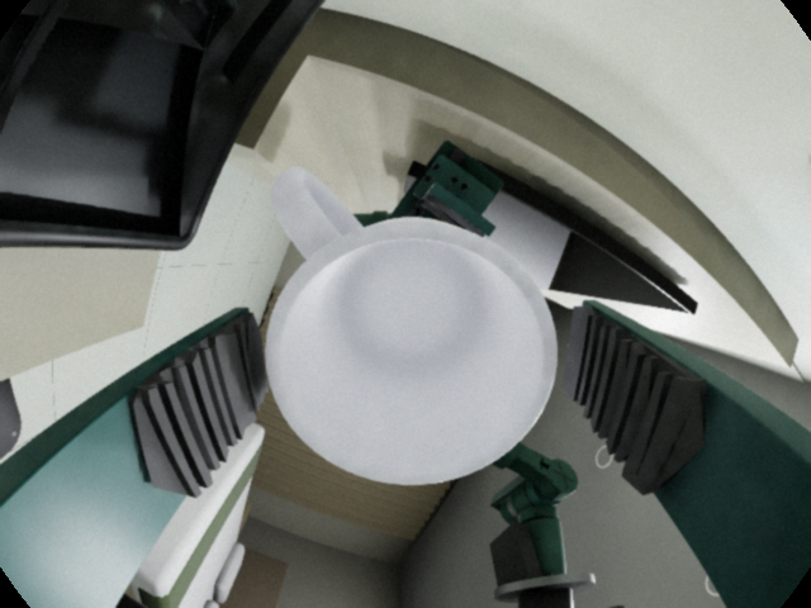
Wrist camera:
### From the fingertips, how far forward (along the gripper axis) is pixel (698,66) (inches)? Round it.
~6 inches

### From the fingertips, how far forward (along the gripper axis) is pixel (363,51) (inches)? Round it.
~14 inches

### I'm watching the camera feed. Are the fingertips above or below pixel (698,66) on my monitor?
below

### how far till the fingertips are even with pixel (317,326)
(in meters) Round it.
~0.02 meters

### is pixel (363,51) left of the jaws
yes

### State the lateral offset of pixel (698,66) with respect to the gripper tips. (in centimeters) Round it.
right 28 centimeters

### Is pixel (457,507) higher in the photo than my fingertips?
no

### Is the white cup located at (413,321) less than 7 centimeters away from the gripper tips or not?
yes

